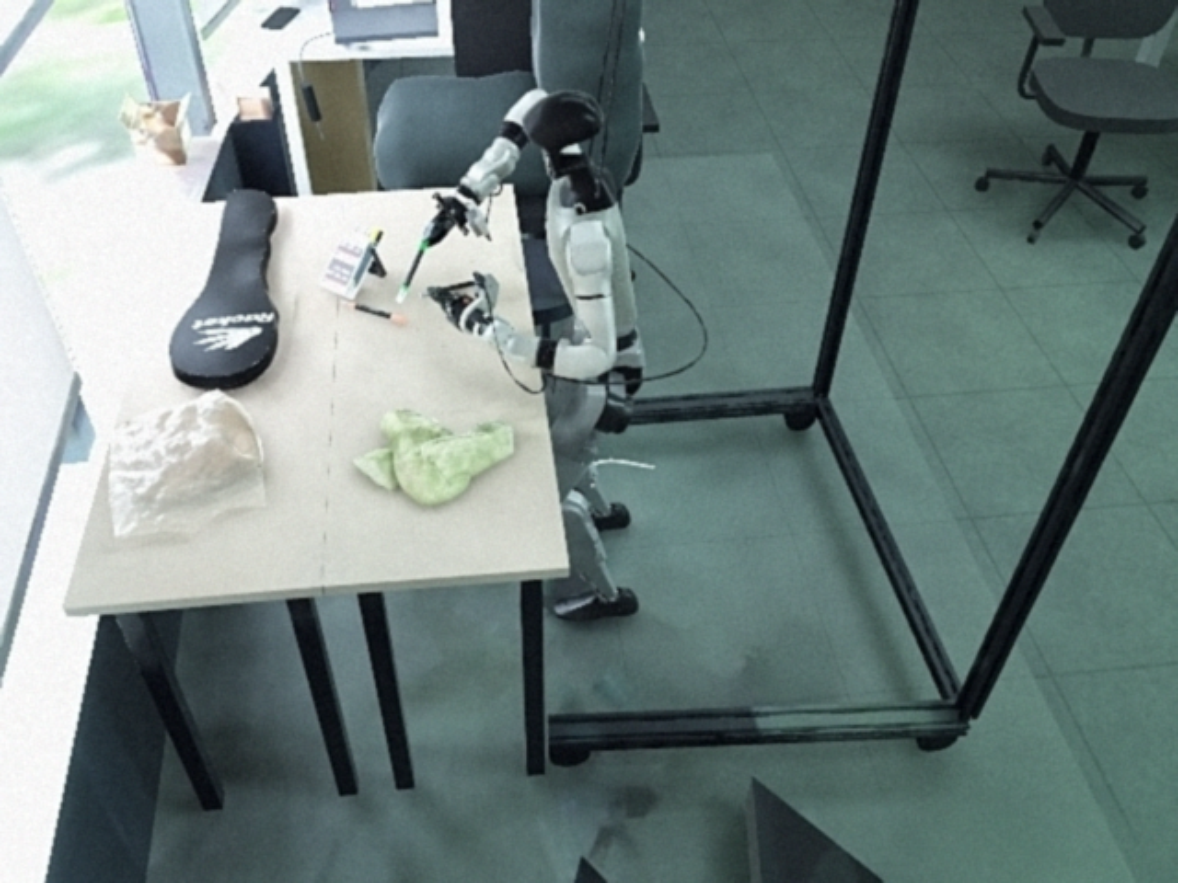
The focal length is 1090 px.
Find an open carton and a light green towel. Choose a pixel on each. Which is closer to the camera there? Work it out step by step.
Open carton: pixel (151, 137), depth ≈ 316.6 cm
Light green towel: pixel (431, 453), depth ≈ 190.8 cm
Comparison: 190.8 < 316.6
Closer: light green towel
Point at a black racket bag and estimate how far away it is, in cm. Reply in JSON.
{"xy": [243, 315], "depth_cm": 217.8}
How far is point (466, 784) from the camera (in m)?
2.353
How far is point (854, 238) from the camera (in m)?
2.727
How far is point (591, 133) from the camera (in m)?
1.900
